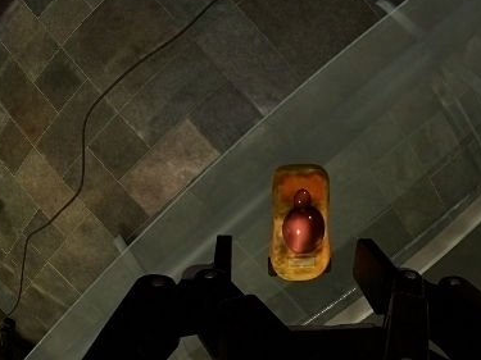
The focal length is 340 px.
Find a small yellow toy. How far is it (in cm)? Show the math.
Pixel: (302, 242)
Opposite edges: (273, 222), (328, 222)
Size in pixels = 328 - 273 = 55 px
Real size ≈ 3.4 cm
Distance from the camera = focal length · real size / size in pixels = 340 · 3.4 / 55 = 21.0 cm
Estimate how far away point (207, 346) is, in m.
0.114
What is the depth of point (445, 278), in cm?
11.8
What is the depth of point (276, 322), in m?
0.088
